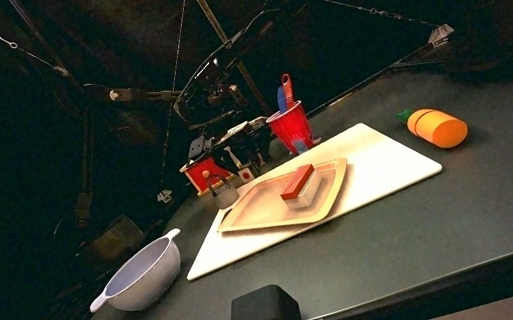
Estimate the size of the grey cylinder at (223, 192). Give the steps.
True size ~ 7.7 cm
Edge pixels: (211, 176), (231, 204)
Size in pixels = sqrt((231 - 211)**2 + (204 - 176)**2) = 34 px
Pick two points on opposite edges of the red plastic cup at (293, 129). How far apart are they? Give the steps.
True size ~ 7.8 cm
Edge pixels: (279, 138), (307, 122)
Size in pixels = sqrt((307 - 279)**2 + (138 - 122)**2) = 32 px
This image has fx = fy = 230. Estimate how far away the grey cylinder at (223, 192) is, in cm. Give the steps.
Distance = focal length * true size / size in pixels = 230 * 7.7 / 34 = 52.1 cm
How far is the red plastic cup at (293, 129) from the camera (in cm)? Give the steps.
Distance = focal length * true size / size in pixels = 230 * 7.8 / 32 = 56.1 cm
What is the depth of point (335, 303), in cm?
19.1
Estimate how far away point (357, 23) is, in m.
0.761
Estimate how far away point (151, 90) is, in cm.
90.2
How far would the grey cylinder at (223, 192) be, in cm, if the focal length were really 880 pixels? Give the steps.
Distance = focal length * true size / size in pixels = 880 * 7.7 / 34 = 199.3 cm
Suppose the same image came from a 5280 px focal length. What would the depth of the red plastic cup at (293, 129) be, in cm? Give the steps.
Distance = focal length * true size / size in pixels = 5280 * 7.8 / 32 = 1287.0 cm
